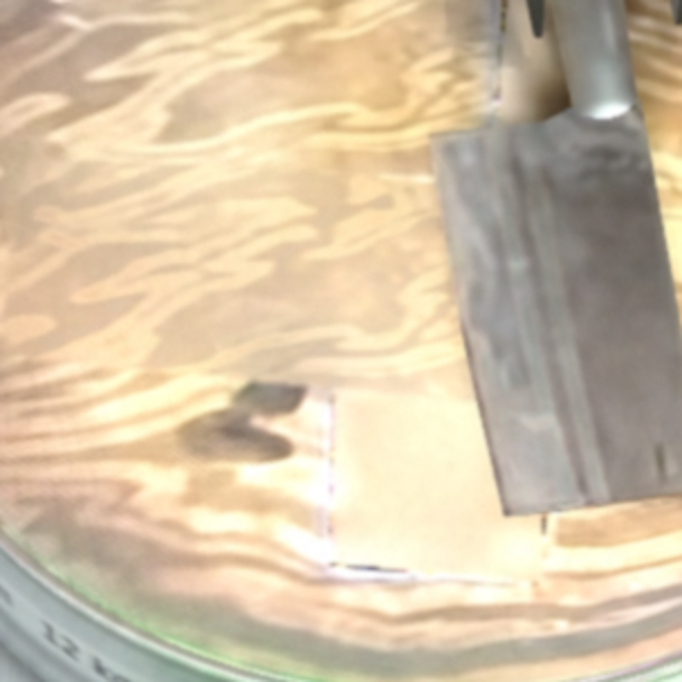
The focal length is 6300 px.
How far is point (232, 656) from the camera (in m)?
2.59
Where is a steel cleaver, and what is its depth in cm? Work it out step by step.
Location: (584, 288)
Endpoints: (442, 225), (656, 187)
Size in the image = √((656 − 442)² + (225 − 187)²) = 217 px
Physical size ≈ 9.5 cm
Distance = focal length × physical size / size in the image = 6300 × 9.5 / 217 = 275.8 cm
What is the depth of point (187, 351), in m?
2.69
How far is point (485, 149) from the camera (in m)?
2.75
